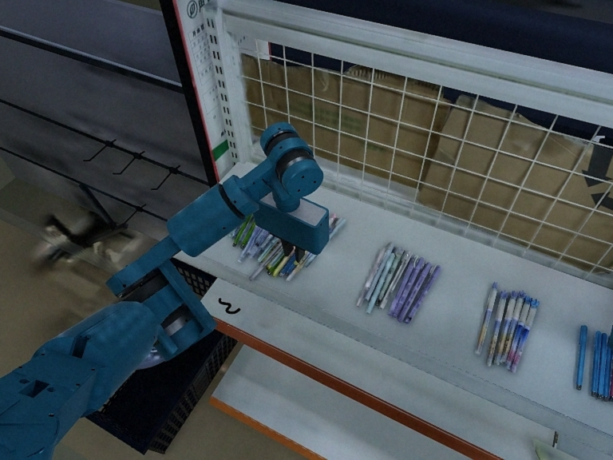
Tell me the distance between the camera and the spot at (392, 213). Give it in m. Format: JSON
Answer:
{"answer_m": 1.030}
Distance of the purple pen at pixel (401, 302) from the lens in m? Format: JSON
Answer:
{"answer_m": 0.877}
Camera distance of the brown cardboard at pixel (563, 154) in m? Format: JSON
Answer:
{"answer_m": 0.766}
Find the real distance, not the image one, between the purple pen at pixel (401, 302) and the blue pen at pixel (596, 373). Give it in m. Format: JSON
Answer:
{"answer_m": 0.344}
i need the depth for the blue pen at pixel (596, 373)
Give it in m. Format: JSON
Answer:
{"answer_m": 0.783}
How far is the spot at (596, 155) from where the picture was taken in m? Format: JSON
Answer:
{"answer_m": 0.740}
